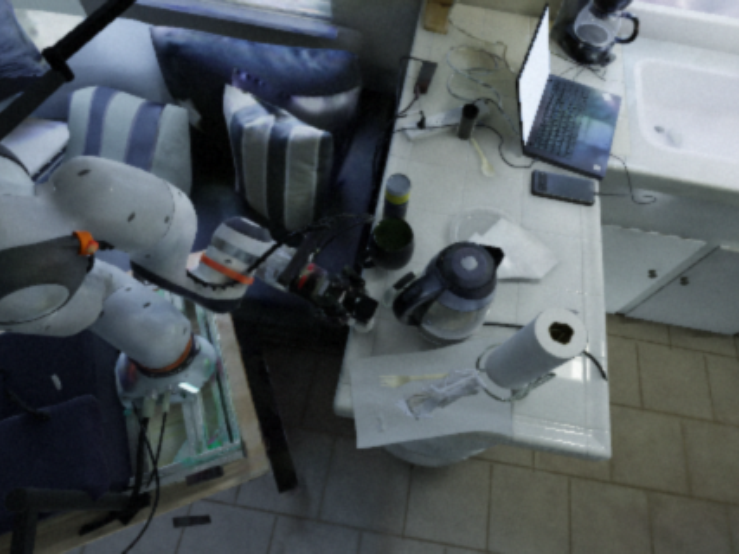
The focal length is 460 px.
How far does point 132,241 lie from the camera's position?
1.926ft

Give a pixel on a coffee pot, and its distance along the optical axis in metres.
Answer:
(585, 28), 1.336 metres

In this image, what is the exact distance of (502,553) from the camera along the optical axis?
163.0 centimetres

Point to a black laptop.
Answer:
(549, 134)

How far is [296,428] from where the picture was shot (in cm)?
180.6

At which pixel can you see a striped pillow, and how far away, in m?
(291, 187), 1.500 m

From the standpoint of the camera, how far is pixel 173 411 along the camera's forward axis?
1.119m

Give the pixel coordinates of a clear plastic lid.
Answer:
[480,217]

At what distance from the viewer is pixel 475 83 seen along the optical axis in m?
1.362

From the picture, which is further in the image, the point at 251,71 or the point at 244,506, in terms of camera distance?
the point at 244,506

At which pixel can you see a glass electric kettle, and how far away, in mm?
[461, 286], 794 mm

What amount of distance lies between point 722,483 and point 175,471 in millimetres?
1985

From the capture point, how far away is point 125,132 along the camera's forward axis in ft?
5.159

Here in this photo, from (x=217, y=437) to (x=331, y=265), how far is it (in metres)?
0.601

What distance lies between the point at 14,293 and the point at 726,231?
173.8 centimetres

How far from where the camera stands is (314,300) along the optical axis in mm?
929

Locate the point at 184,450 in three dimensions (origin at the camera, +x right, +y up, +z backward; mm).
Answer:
(-409, -386, -1048)

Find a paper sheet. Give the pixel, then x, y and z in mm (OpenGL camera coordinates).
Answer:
[388,426], at (39, -295, -910)

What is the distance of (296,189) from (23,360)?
837 mm

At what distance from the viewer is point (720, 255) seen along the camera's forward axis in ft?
4.873

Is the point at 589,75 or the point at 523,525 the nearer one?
the point at 589,75

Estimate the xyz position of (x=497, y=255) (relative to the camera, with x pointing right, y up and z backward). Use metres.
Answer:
(0.236, 0.040, -0.836)

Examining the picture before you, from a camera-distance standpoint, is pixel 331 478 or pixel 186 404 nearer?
pixel 186 404
